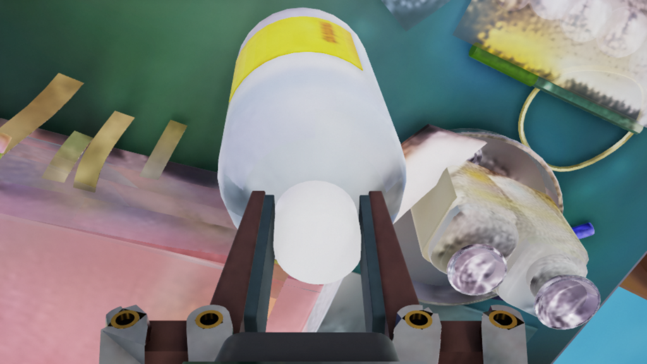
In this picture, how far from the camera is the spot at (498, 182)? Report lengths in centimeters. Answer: 45.4 cm
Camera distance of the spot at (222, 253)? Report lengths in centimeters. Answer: 35.7 cm
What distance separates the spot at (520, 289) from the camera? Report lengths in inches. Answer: 16.4 in
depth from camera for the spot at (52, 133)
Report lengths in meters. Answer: 0.457 m
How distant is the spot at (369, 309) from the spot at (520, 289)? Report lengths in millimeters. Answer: 295 mm
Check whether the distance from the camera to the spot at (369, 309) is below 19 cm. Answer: yes
